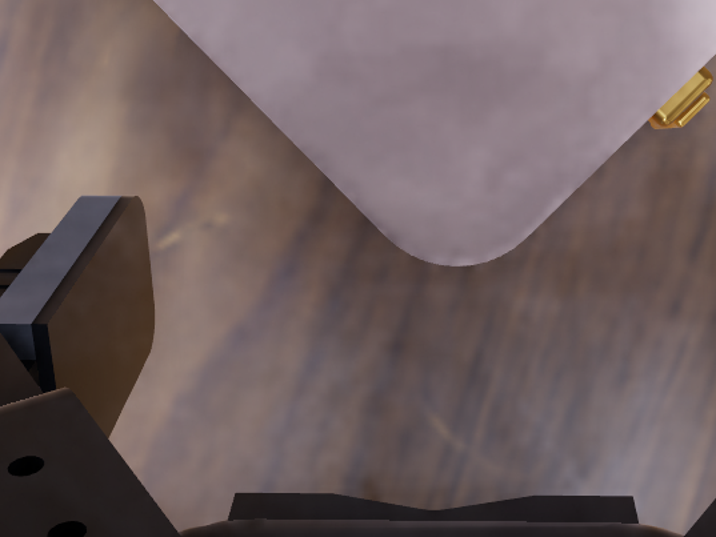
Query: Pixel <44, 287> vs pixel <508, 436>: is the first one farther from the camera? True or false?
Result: False.
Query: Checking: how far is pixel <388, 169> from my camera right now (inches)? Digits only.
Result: 5.6
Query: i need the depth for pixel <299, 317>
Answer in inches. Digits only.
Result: 7.8
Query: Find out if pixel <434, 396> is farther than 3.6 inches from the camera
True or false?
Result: True.
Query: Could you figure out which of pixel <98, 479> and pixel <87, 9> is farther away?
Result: pixel <87, 9>
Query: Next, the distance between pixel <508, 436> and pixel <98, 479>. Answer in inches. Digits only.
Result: 4.7
